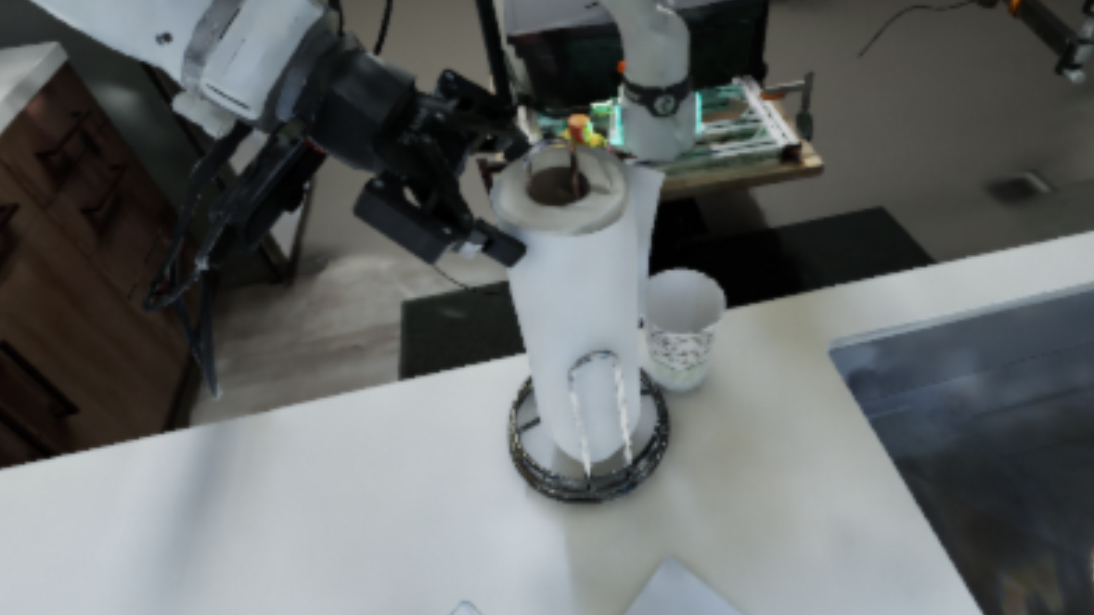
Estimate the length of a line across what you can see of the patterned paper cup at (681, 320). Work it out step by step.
True span ≈ 12.9 cm
Opposite edges: (671, 389), (689, 270)
Span in the image = √((689 − 671)² + (389 − 270)²) = 120 px
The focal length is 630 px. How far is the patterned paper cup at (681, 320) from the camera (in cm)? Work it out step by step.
Distance = focal length × true span ÷ span in the image = 630 × 12.9 ÷ 120 = 67.7 cm
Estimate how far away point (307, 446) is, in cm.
65.1
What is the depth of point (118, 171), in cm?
151.4
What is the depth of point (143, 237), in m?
1.608
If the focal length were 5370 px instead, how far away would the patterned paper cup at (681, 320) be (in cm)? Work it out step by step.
Distance = focal length × true span ÷ span in the image = 5370 × 12.9 ÷ 120 = 577.3 cm
